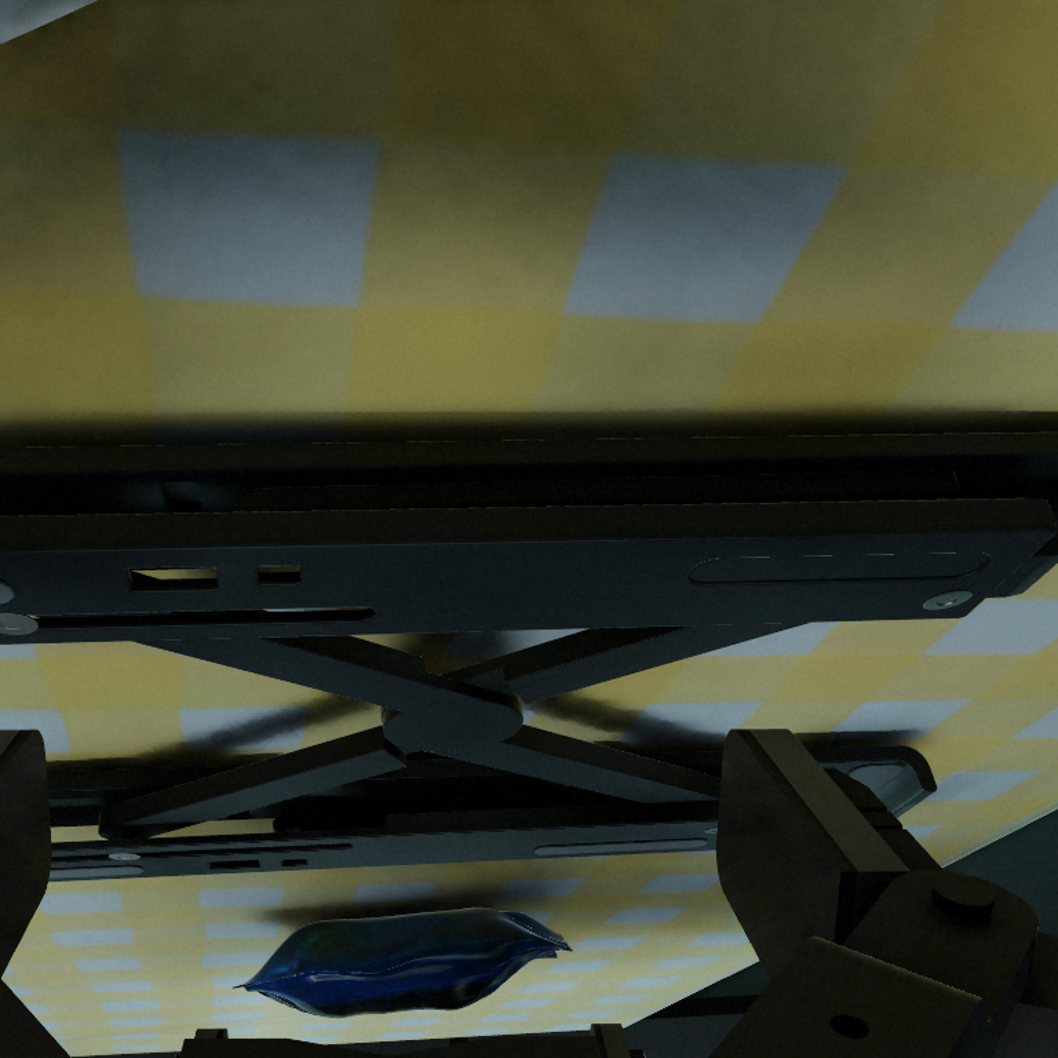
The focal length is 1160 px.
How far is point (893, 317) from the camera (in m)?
0.16
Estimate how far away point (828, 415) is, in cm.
17.7
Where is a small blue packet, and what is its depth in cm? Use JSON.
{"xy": [391, 977], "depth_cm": 41.5}
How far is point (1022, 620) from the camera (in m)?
0.25
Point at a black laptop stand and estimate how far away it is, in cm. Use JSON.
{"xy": [685, 529], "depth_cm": 16.4}
